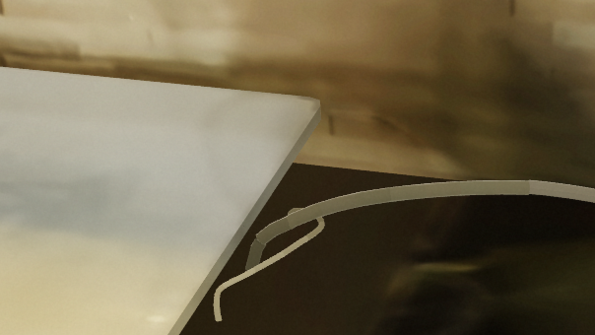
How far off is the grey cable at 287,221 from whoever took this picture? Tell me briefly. The grey cable at 287,221 has a depth from the camera of 8.0 ft.
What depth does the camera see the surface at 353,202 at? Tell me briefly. Relative to the camera, the surface at 353,202 sits at a depth of 7.9 ft.
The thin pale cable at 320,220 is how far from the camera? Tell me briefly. The range from the camera to the thin pale cable at 320,220 is 8.0 ft.
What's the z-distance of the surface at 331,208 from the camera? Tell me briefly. The surface at 331,208 appears at a camera distance of 7.9 ft.
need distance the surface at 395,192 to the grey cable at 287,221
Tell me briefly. As the crow flies, the surface at 395,192 to the grey cable at 287,221 is 0.4 ft.
